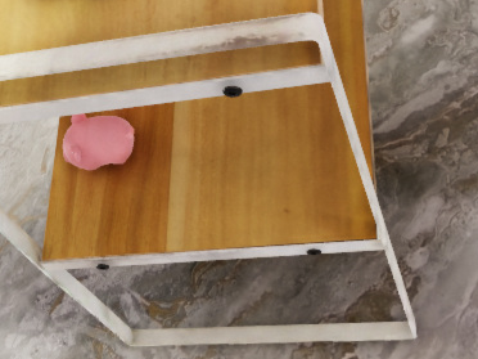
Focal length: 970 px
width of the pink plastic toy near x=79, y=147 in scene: 4.3 centimetres.
